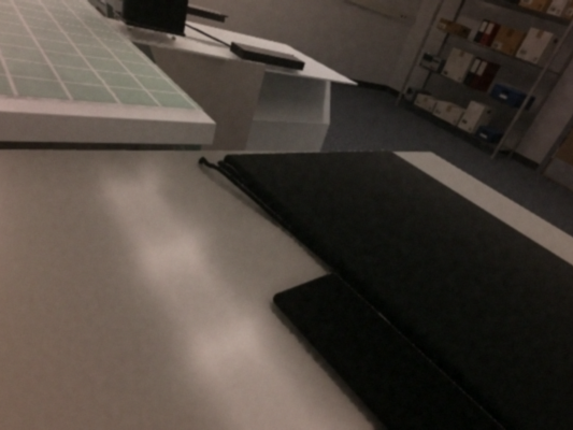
**Question:** Estimate the distance from the camera to the black cable at (254, 197).
**Answer:** 0.340 m

**Question:** In terms of distance from the camera, does the phone at (354, 327) exceed pixel (80, 138)? Answer yes or no.
**Answer:** No

**Question:** Would you say pixel (556, 395) or pixel (361, 208) is farther from the camera?
**Answer:** Pixel (361, 208)

**Question:** How much distance lies between the black cable at (254, 197) and pixel (36, 214), point to point?
**Answer:** 0.156 m

